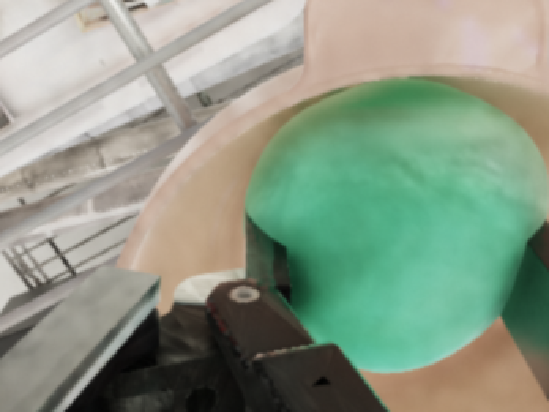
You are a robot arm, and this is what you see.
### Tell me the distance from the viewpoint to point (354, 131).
14.2 centimeters

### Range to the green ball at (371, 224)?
13.5 centimeters

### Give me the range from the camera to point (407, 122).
14.1 centimeters

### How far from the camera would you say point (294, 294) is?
14.7 centimeters

